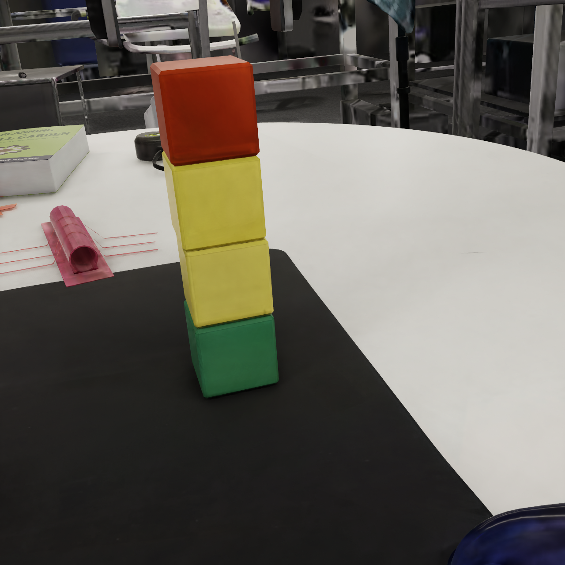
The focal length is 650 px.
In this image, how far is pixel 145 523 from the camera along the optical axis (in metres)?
0.322

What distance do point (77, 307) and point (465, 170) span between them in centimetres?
54.4

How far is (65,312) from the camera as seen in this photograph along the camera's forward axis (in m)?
0.545

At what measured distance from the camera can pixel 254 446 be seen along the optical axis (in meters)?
0.370

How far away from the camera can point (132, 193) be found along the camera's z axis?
864 millimetres

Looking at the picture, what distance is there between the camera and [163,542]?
1.016 ft

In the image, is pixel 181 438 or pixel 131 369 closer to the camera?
pixel 181 438

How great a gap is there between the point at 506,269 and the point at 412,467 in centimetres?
27.9

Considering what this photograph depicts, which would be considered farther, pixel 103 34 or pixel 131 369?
pixel 131 369

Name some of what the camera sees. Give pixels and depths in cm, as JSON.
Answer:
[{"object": "pink tube", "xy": [68, 238], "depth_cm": 63.7}, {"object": "green cube", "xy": [247, 361], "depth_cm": 41.0}, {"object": "yellow cube", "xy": [239, 276], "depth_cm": 38.7}, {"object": "red cube", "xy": [203, 93], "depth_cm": 34.2}, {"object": "thick green book", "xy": [31, 155], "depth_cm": 90.5}]

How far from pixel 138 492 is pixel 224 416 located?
2.93 inches

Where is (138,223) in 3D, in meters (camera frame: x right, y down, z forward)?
(-0.166, -0.068, 0.750)

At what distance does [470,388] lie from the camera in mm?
411

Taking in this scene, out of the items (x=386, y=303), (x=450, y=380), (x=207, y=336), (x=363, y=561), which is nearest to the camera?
(x=363, y=561)

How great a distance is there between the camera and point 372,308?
1.700 ft

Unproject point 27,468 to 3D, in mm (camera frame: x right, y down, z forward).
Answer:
(-143, 104, 365)

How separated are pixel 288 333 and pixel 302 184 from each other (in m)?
0.402

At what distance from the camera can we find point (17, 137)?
1.040m
